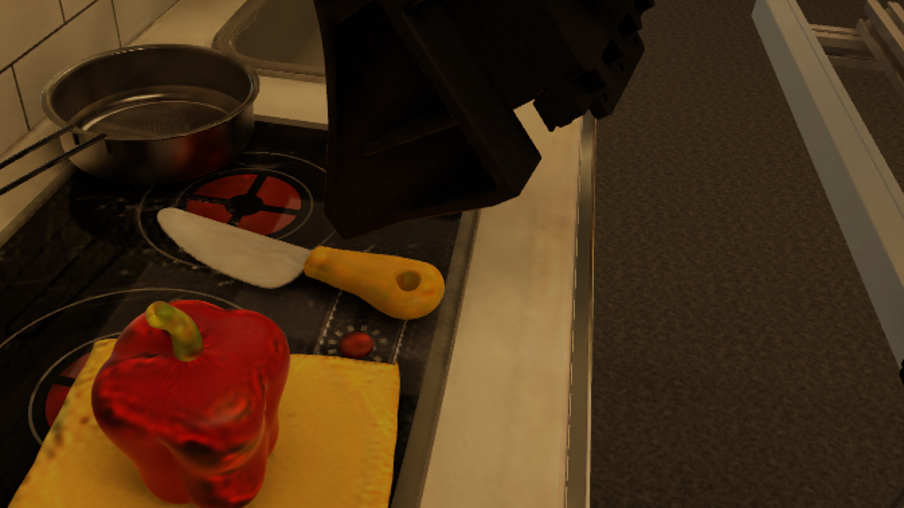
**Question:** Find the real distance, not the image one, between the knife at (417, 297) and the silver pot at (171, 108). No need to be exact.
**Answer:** Somewhere around 8 in.

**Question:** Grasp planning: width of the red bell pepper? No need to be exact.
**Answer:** Around 2 in, I'd say.

